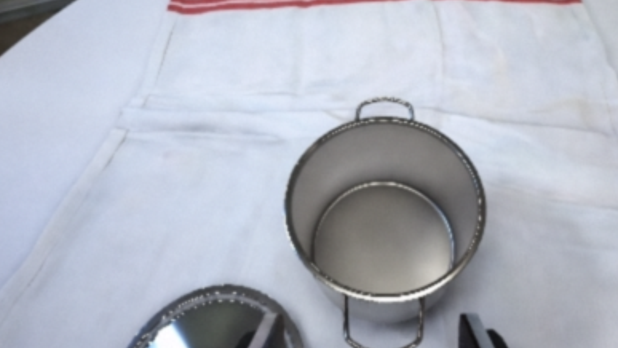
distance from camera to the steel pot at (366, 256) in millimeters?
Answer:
244 millimeters.
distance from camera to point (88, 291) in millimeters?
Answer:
264 millimeters.
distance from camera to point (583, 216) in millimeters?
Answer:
234 millimeters.
